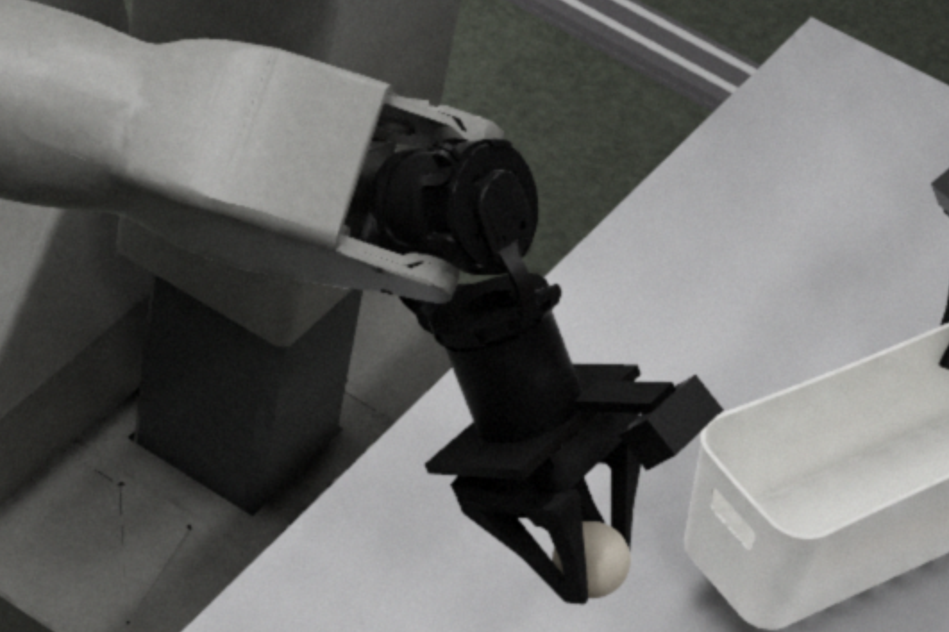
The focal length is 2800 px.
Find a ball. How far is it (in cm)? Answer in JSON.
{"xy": [608, 565], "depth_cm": 143.6}
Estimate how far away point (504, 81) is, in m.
2.929
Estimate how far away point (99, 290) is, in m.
2.120
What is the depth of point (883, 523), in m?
1.549
